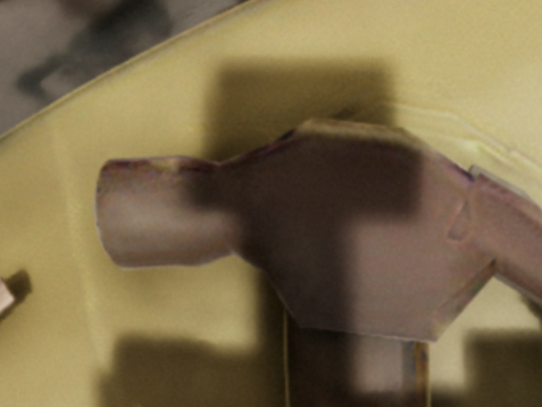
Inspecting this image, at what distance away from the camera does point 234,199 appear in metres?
0.118

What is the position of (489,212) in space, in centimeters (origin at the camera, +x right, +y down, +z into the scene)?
(3.9, 0.2, 10.2)

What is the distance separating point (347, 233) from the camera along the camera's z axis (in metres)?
0.109

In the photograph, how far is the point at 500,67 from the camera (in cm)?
14.1

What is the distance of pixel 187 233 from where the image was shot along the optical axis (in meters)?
0.121

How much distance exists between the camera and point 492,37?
0.143m

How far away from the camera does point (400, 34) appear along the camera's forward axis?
0.148m

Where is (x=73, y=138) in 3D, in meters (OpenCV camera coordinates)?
(-0.053, -0.017, 0.157)

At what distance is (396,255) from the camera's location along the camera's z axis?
0.106m

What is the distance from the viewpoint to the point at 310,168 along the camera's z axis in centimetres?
11.3

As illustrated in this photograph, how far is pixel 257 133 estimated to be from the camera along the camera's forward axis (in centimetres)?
14.9

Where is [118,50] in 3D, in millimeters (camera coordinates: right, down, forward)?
(-243, -234, 915)
